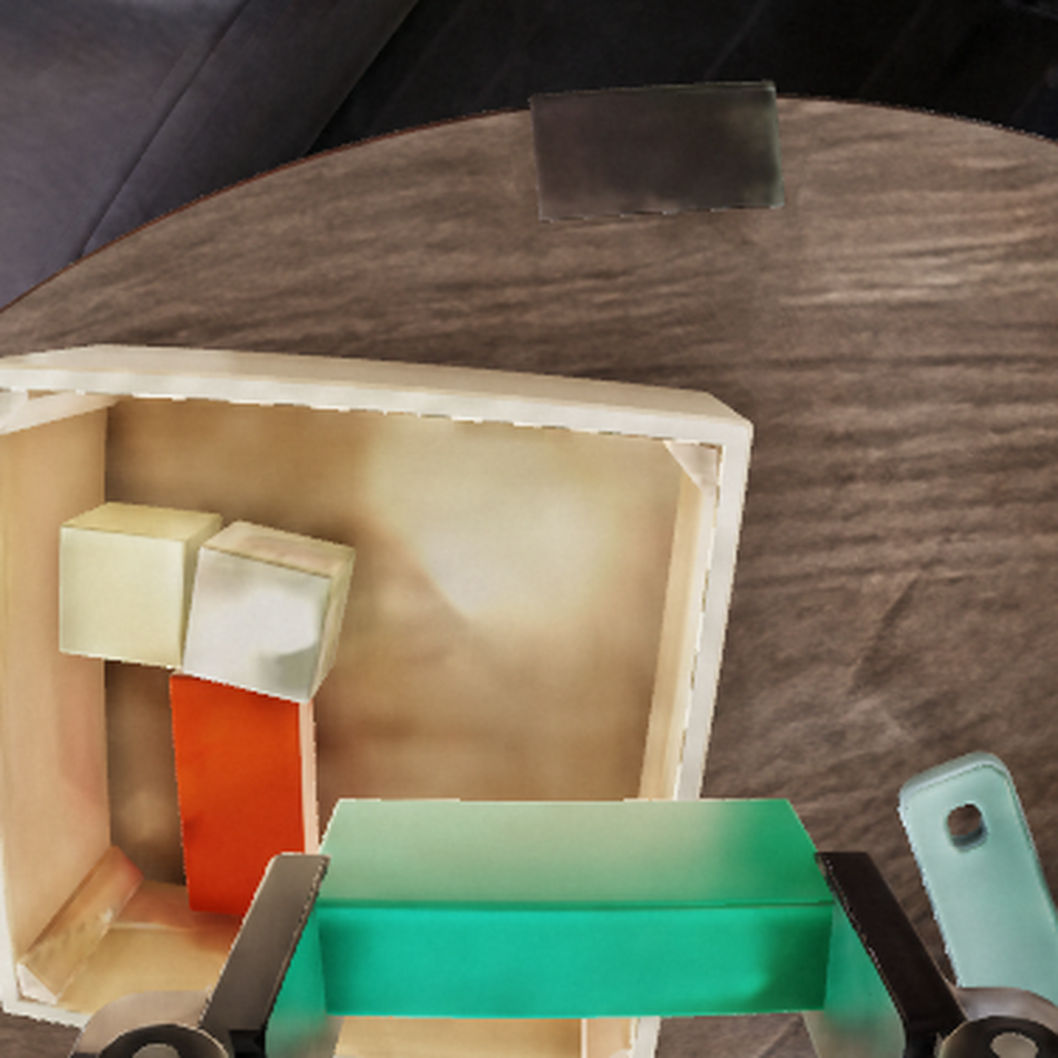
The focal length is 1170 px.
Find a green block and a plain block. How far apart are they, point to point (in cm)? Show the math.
Green block: pixel (512, 949), depth ≈ 11.9 cm
Plain block: pixel (108, 602), depth ≈ 22.2 cm
Difference across the image ≈ 9.1 cm
Depth difference = 22.2 - 11.9 = 10.3 cm
Straight-line distance = √(difference across the image² + depth difference²) = √(9.1² + 10.3²) = 13.7 cm
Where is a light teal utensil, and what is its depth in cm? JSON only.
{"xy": [1014, 907], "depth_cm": 19.7}
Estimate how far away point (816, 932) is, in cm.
11.9
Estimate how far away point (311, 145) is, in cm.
117.1
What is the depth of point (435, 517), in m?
0.24
